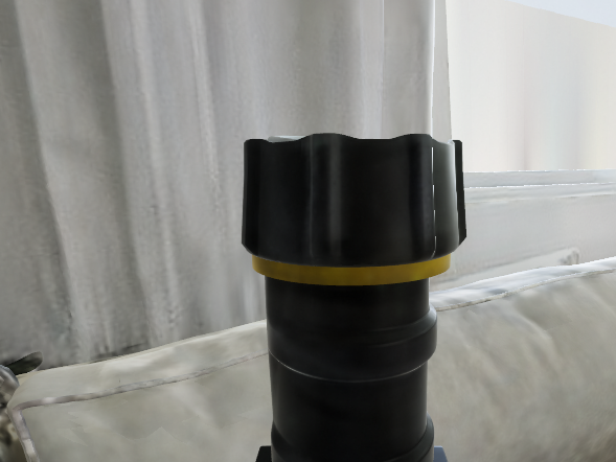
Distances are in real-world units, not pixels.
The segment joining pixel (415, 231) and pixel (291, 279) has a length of 27 mm.
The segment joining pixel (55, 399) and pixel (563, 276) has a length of 544 mm.
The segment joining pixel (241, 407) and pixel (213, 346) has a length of 76 mm.
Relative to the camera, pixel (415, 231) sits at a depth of 80 mm.
